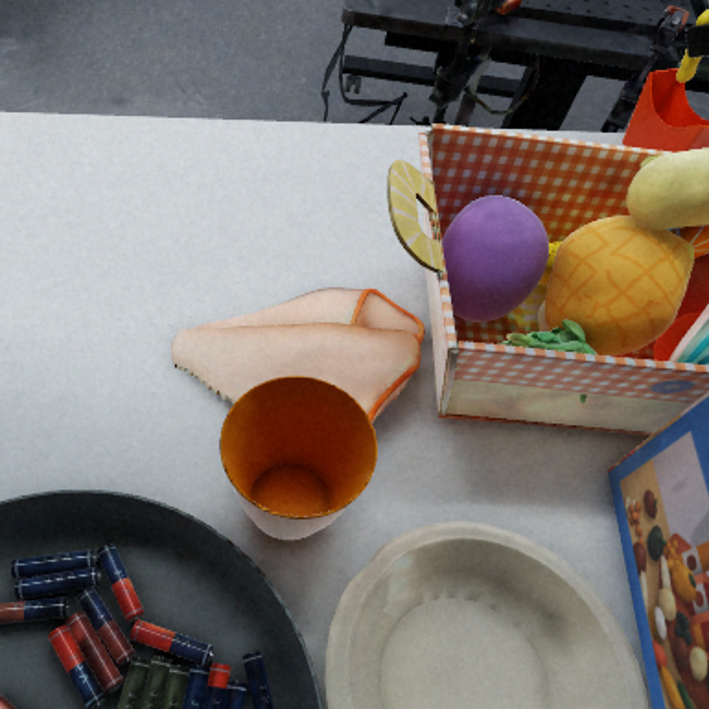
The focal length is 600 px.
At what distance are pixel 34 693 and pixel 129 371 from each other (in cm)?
19.9

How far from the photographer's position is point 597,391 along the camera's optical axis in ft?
1.213

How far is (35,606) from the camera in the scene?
11.43 inches

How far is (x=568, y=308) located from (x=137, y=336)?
0.287 meters

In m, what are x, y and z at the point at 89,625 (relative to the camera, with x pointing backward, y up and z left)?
(-0.292, -0.142, 0.140)

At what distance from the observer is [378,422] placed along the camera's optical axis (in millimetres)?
405

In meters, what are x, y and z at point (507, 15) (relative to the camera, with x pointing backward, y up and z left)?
(-0.826, 0.424, -0.185)

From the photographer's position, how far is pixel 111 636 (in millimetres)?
289

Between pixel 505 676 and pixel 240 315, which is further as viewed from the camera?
pixel 240 315

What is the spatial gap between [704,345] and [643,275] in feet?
0.175

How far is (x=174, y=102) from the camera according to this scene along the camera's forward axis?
6.434 feet

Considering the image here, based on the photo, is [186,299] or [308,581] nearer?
[308,581]

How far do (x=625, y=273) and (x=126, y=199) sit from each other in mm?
369

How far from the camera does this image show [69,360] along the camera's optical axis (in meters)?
0.392

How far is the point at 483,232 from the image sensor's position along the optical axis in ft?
1.335

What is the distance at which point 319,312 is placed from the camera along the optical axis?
0.438 metres

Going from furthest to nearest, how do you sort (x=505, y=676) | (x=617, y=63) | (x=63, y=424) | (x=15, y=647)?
(x=617, y=63) → (x=63, y=424) → (x=505, y=676) → (x=15, y=647)
